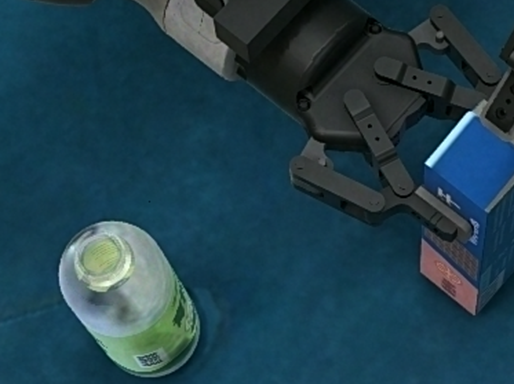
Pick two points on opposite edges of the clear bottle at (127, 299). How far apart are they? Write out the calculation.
True size ≈ 6.1 cm
Opposite edges: (86, 327), (173, 270)
Size in pixels = √((173 - 86)² + (327 - 270)²) = 104 px
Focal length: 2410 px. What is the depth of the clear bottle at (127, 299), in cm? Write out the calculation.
Distance = focal length · true size / size in pixels = 2410 · 6.1 / 104 = 141.4 cm
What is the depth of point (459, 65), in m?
1.40
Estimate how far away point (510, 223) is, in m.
1.39
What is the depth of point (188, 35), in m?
1.39
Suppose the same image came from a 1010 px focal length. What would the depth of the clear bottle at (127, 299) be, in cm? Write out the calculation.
Distance = focal length · true size / size in pixels = 1010 · 6.1 / 104 = 59.2 cm
